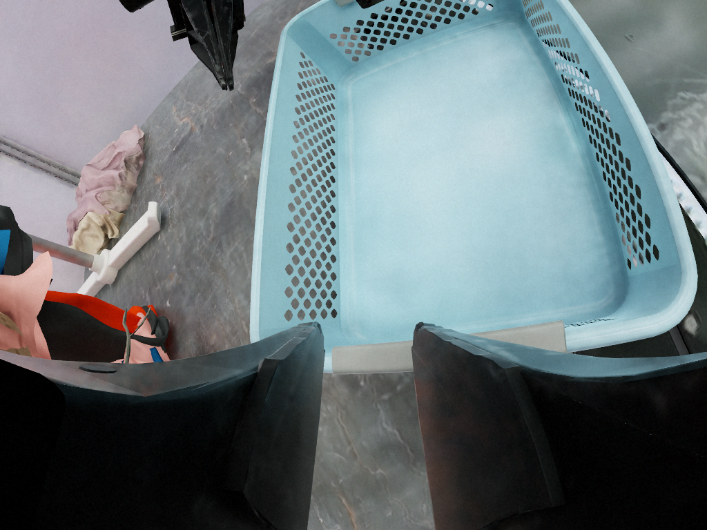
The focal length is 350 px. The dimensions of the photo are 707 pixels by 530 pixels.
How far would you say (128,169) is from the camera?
0.534 meters

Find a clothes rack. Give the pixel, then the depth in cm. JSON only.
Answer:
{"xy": [130, 243], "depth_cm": 45.7}

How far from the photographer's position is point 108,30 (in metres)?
0.496

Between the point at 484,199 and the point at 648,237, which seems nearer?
the point at 648,237

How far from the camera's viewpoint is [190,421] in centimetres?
2.3

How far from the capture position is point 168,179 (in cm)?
48.6

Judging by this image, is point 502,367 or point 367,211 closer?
point 502,367

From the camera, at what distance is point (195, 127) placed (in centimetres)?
49.1

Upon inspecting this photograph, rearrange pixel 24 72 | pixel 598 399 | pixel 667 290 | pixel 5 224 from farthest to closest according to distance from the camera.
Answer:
pixel 24 72, pixel 5 224, pixel 667 290, pixel 598 399

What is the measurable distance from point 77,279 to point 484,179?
854 mm

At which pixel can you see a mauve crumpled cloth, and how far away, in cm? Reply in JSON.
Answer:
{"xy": [101, 179], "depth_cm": 50.7}

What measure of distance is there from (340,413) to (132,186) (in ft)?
1.840

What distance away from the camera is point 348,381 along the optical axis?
248mm

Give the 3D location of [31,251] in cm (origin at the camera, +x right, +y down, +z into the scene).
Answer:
(-24.7, -1.0, 19.0)

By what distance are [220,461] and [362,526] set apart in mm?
252

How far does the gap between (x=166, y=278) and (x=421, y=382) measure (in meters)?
0.418

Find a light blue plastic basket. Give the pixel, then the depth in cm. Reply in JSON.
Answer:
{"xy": [424, 174], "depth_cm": 25.6}

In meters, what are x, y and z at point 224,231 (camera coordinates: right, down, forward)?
(-0.143, -0.037, 0.369)

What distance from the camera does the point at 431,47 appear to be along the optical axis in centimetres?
28.3

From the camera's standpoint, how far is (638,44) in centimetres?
18.0
